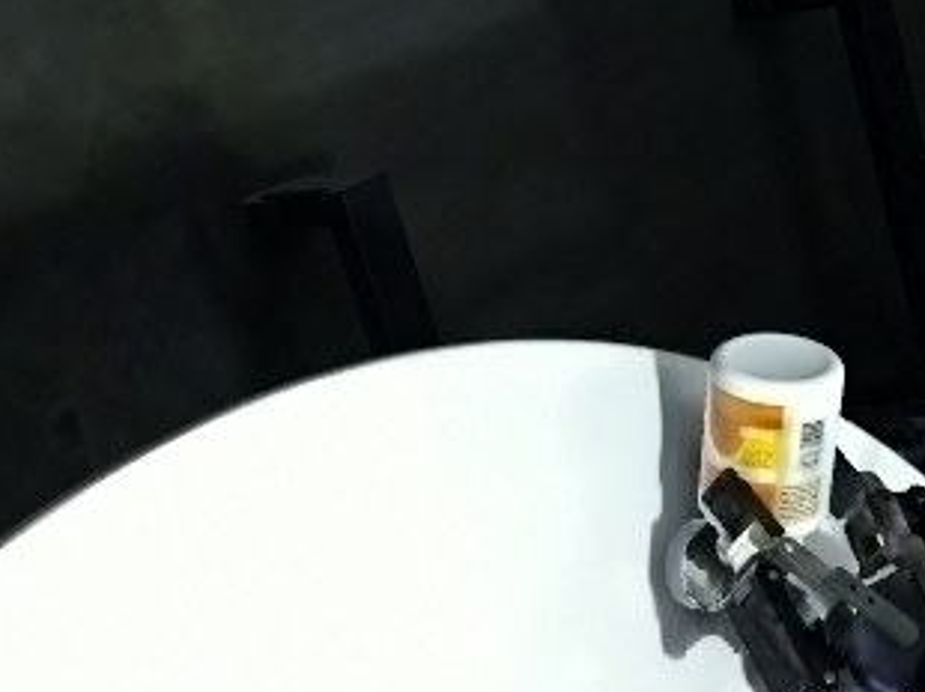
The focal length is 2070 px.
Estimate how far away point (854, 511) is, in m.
0.90
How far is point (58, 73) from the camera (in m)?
1.84
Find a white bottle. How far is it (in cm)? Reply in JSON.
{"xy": [780, 425], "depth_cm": 84.3}
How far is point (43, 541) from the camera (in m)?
0.73
